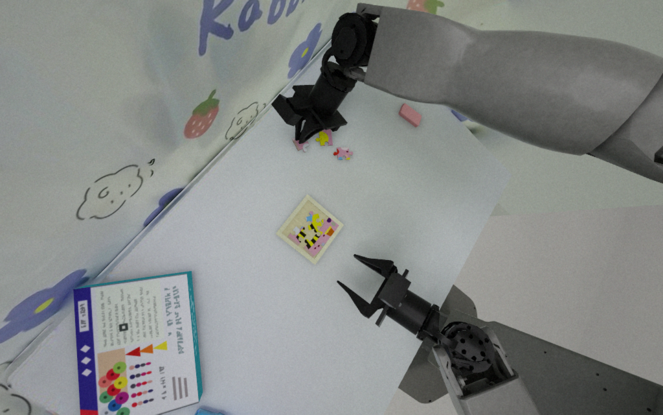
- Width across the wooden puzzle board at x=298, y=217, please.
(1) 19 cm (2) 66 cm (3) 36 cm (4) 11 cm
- (4)
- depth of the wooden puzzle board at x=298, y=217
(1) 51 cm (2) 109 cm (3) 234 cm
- (1)
